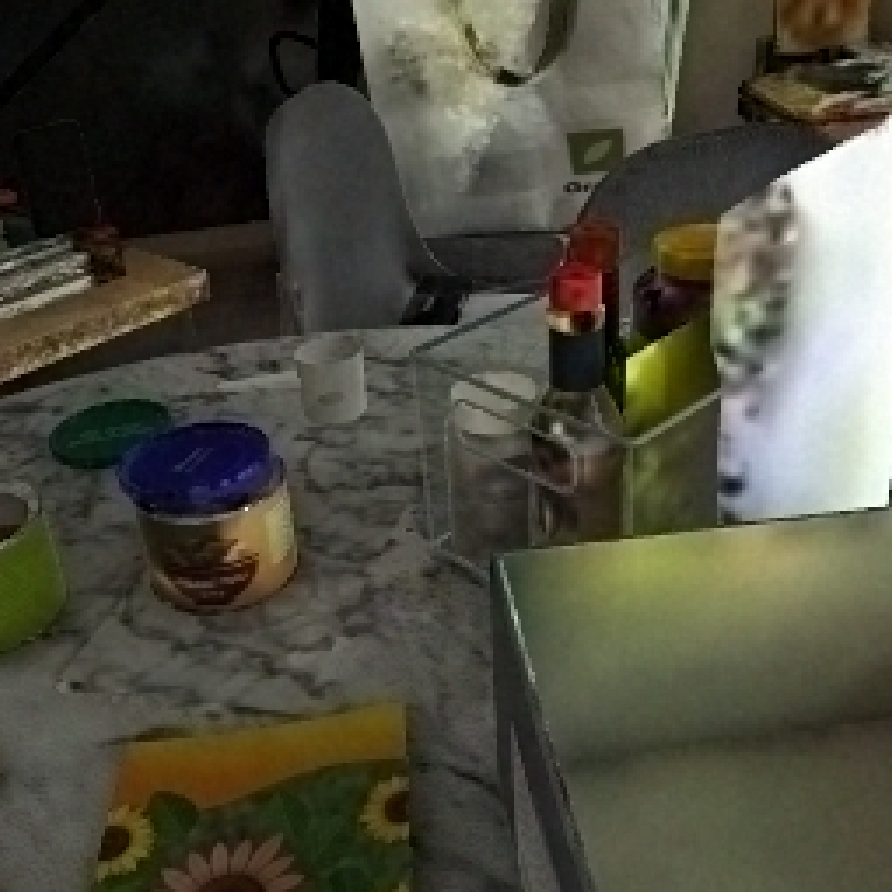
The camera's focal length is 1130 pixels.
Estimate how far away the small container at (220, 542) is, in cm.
61.8
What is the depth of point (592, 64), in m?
1.791
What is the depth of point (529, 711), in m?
0.367
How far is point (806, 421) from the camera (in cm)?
54.4
